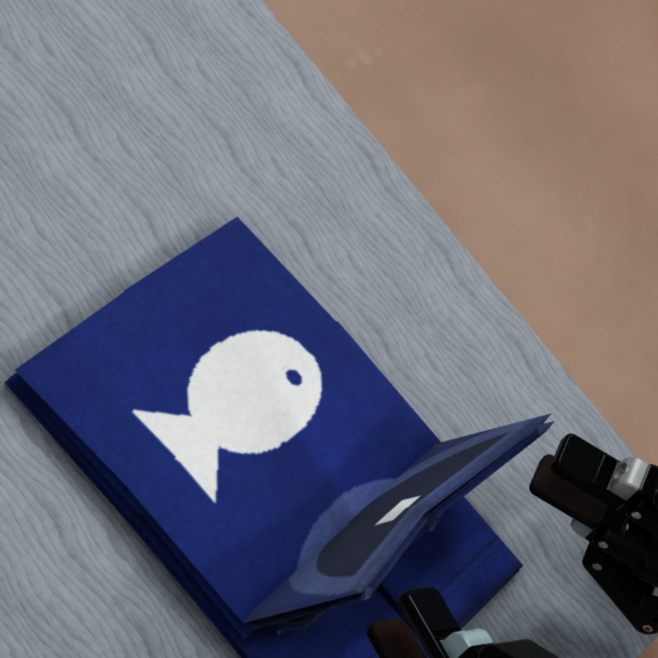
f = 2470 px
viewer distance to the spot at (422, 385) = 1.257 m
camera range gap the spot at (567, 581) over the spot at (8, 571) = 0.182 m
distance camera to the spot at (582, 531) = 1.177 m
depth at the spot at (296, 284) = 1.217 m
